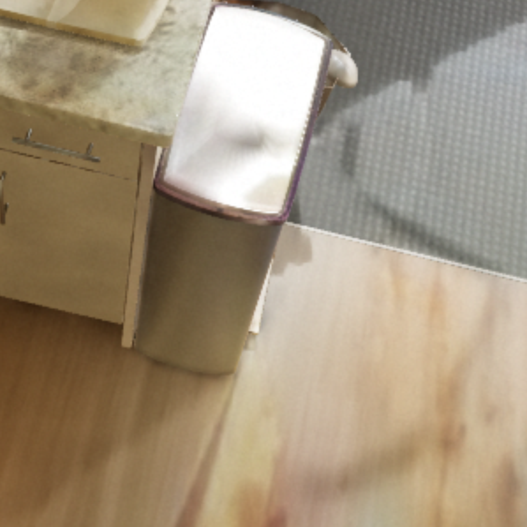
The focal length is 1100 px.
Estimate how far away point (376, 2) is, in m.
3.16
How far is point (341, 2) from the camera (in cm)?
314.1
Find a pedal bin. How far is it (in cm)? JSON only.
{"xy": [233, 120], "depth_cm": 202.9}
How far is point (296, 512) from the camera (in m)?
2.37
